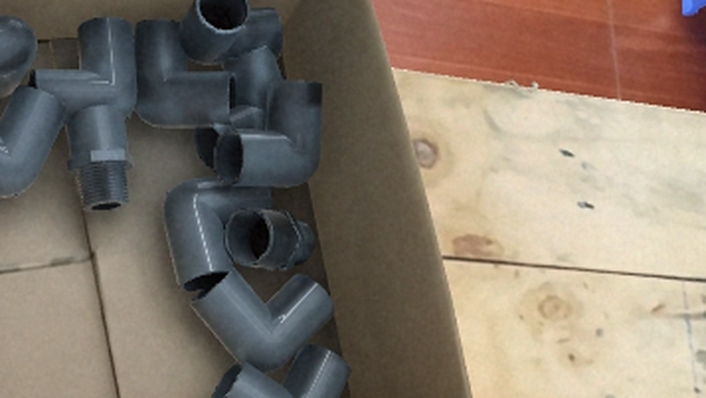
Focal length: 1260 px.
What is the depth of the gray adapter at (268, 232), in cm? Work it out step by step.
Physical size ≈ 2.6 cm
Endpoints: (268, 210), (268, 269)
Size in pixels = 269 − 210 = 59 px
Depth = focal length × physical size ÷ size in pixels = 1260 × 2.6 ÷ 59 = 55.5 cm
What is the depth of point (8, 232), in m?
0.548
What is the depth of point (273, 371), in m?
0.566
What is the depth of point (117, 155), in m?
0.547
